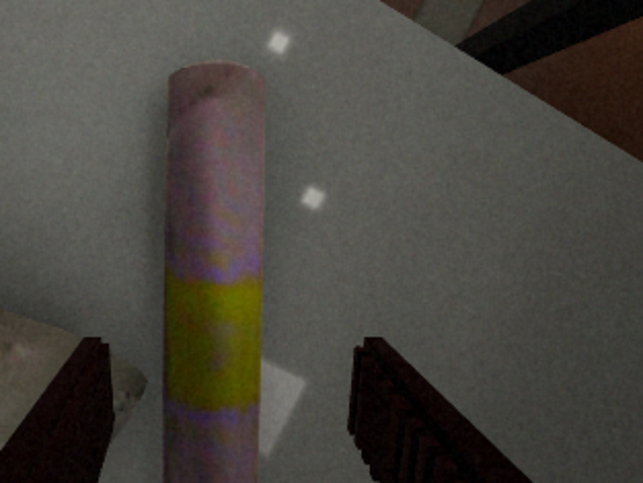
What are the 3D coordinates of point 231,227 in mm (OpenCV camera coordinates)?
(-28, -4, 109)

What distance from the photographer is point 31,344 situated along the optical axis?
0.329 feet

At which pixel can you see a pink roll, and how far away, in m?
(200, 457), 0.110 m

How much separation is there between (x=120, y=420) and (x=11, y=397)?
1.18 inches

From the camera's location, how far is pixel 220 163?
10.6 cm

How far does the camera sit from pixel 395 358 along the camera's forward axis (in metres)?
0.086

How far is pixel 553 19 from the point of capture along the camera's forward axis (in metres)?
0.403

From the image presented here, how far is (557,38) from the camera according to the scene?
0.423m

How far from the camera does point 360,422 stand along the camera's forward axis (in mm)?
88

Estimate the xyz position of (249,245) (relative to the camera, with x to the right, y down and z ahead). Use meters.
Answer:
(-0.024, 0.001, 0.114)

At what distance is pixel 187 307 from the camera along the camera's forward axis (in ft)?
0.353

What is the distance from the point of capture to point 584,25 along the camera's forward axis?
15.81 inches

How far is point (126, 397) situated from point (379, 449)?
0.068m

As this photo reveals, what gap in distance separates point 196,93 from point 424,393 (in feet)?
0.291
